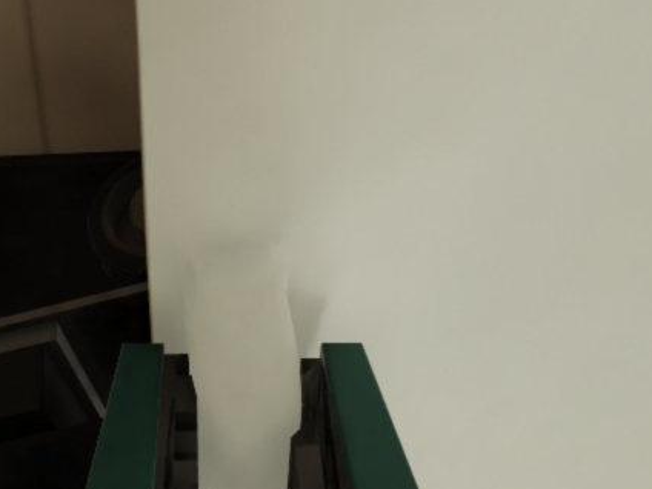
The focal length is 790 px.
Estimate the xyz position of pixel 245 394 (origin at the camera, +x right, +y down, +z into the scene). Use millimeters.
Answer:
(-7, 13, 65)

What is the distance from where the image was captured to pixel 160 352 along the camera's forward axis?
73mm

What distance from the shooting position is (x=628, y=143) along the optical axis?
0.273 feet

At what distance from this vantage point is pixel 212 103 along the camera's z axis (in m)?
0.063

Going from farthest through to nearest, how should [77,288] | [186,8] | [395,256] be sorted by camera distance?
[77,288], [395,256], [186,8]

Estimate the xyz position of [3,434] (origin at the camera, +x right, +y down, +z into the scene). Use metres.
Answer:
(-0.214, 0.126, 0.491)

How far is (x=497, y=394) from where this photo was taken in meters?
0.112

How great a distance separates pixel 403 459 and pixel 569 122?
0.117 feet

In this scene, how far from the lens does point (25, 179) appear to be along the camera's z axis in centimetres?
74.9

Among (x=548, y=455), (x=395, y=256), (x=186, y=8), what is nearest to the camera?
(x=186, y=8)

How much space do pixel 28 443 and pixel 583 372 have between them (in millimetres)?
418

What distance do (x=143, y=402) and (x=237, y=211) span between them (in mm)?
19

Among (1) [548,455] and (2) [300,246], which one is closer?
(2) [300,246]

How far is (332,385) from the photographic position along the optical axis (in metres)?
0.072

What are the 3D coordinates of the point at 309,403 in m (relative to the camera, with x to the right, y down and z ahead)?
(-0.002, 0.014, 0.070)

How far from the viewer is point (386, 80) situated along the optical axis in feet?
0.219

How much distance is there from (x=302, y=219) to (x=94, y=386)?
566mm

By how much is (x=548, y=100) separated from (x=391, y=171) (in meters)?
0.016

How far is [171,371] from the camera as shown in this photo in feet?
0.235

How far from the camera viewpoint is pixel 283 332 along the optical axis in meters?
0.067

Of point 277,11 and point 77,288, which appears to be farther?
point 77,288

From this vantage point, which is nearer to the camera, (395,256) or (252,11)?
(252,11)
